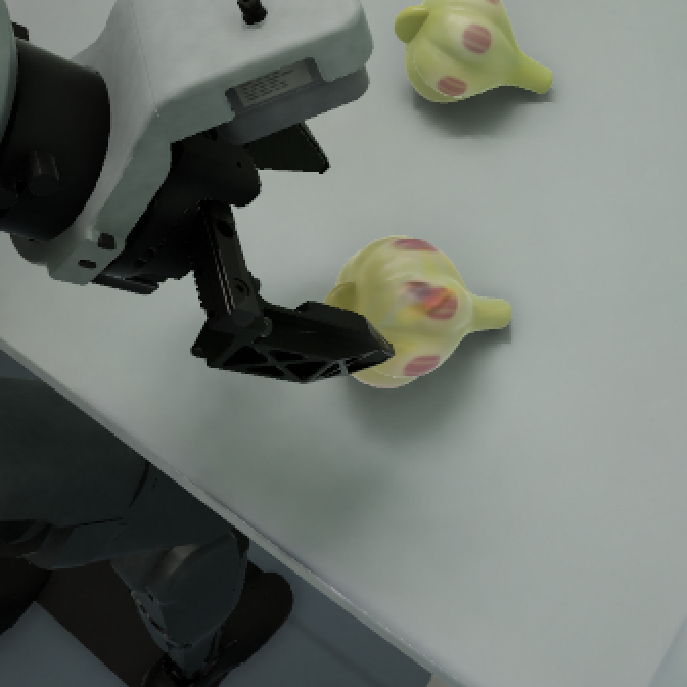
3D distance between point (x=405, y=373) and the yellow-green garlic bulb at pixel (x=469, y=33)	174 mm
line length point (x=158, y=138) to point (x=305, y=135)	119 mm
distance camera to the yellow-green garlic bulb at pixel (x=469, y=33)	385 mm
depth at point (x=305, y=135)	316 mm
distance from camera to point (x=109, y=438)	493 mm
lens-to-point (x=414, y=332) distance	308 mm
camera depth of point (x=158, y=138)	205 mm
